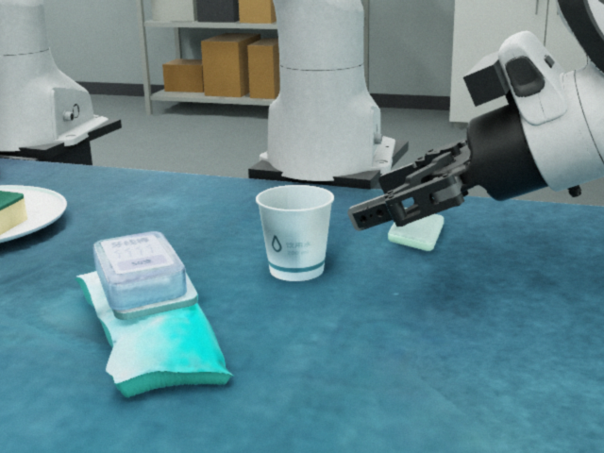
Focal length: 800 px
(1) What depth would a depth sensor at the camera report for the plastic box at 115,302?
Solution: about 23.7 inches
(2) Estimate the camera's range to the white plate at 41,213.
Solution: about 36.7 inches
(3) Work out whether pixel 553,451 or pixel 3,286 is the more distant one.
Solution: pixel 3,286
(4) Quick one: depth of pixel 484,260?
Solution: about 31.4 inches
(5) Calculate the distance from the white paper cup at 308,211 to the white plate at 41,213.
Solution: about 14.6 inches
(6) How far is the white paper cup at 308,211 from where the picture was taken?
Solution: about 28.6 inches
